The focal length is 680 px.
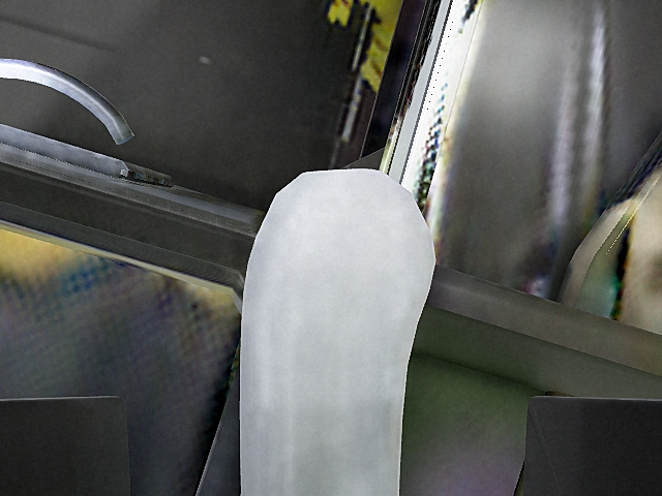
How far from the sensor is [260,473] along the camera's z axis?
0.096 metres

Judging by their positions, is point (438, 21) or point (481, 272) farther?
point (438, 21)

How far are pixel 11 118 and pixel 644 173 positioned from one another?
972 mm

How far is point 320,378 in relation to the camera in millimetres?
93

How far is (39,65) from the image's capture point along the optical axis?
39.7 centimetres

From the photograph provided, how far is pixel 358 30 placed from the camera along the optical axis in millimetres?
1000

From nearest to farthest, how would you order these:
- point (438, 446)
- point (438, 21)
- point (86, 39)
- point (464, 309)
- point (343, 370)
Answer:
point (343, 370)
point (464, 309)
point (438, 446)
point (438, 21)
point (86, 39)

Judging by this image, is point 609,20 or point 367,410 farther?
point 609,20

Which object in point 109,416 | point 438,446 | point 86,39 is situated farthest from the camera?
point 86,39

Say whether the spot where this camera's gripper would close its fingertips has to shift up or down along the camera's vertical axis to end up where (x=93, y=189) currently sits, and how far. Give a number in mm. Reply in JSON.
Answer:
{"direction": "up", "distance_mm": 38}

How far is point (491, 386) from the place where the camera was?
0.155 m

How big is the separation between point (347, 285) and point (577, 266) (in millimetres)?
89

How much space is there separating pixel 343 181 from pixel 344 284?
1.4 cm

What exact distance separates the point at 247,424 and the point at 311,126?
0.928 meters

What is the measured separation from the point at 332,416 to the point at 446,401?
0.066 m

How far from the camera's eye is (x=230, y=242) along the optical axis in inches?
6.54

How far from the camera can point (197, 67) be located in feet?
3.218

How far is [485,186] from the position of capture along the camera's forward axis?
6.43 inches

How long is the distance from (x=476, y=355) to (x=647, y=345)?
3.4cm

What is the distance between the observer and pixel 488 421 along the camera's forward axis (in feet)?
0.510

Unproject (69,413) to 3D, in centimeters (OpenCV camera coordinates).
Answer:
(-2.4, 1.5, 6.2)

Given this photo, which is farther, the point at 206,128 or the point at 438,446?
the point at 206,128

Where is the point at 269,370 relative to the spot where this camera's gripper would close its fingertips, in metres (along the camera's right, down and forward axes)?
(-0.008, -0.007, 0.012)

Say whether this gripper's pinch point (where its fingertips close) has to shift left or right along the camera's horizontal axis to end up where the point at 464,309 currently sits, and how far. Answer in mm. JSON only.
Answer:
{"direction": "right", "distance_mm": 23}

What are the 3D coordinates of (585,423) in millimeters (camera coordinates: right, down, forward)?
(23, 16, 61)

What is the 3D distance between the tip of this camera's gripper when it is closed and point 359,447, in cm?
1.8

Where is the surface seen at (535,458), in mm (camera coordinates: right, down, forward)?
(23, 23, 75)
